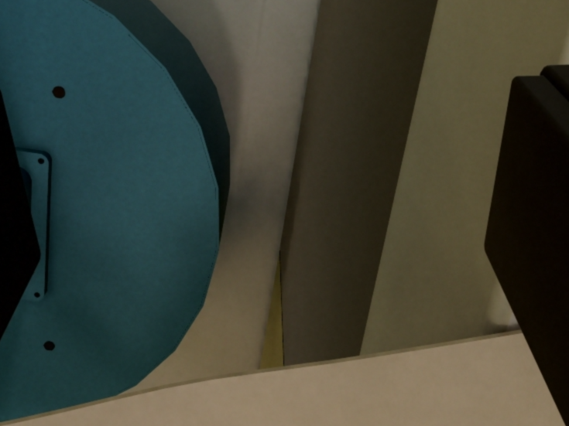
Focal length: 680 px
Of the point at 542,110 and the point at 407,251, the lower depth value goes to the point at 542,110.
The estimated distance from the point at 5,23 to the point at 542,110 is twenty-eight inches.
Of the point at 408,199 and the point at 125,208, the more distant from the viewpoint is the point at 125,208.
Between the point at 320,260 and the point at 382,15, the one lying at greater depth is the point at 320,260.
The Euclidean distance from the point at 125,208 to the point at 408,199 measures twenty-four inches.
The Euclidean distance from the point at 320,260 to the point at 382,15 measures eight inches.
In this image, the depth of the point at 5,23 is roughly twenty-seven inches.
